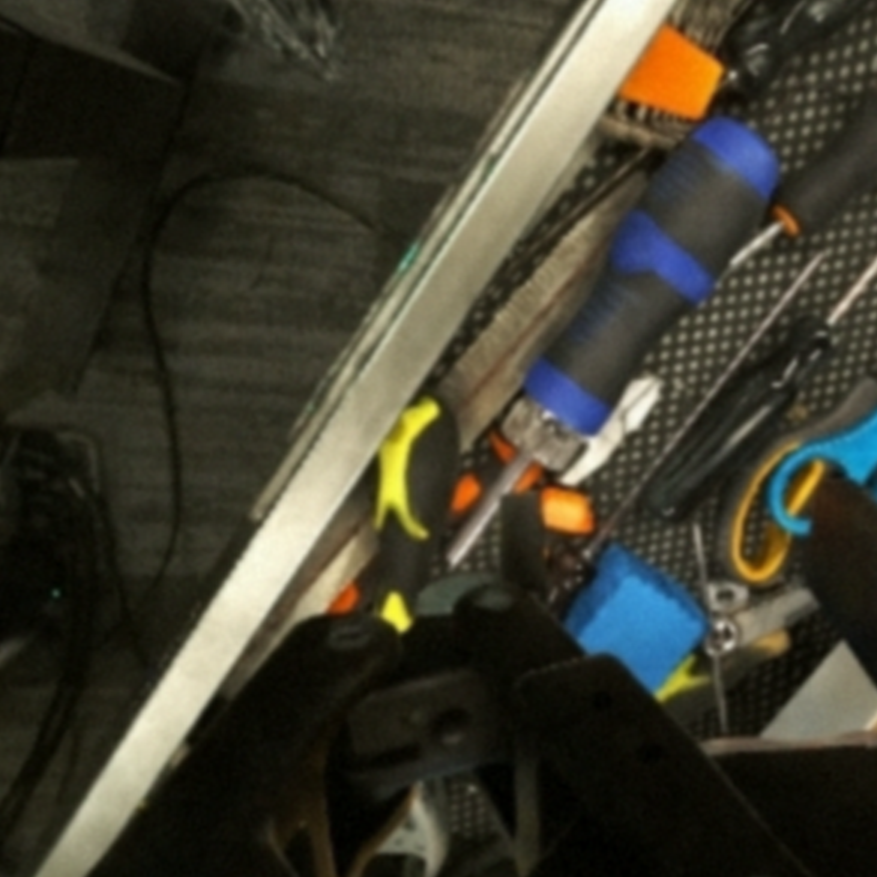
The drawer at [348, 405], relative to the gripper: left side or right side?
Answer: Left
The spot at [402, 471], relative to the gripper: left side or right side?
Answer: Left
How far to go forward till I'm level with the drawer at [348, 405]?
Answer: 4.6 inches
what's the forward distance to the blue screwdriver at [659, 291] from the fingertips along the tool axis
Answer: 5.8 inches
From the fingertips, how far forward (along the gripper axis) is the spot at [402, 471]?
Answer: 5.2 inches
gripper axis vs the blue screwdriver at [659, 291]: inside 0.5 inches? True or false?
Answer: False
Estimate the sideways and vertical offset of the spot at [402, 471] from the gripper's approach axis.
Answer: Left by 2.6 inches and down by 1.4 inches
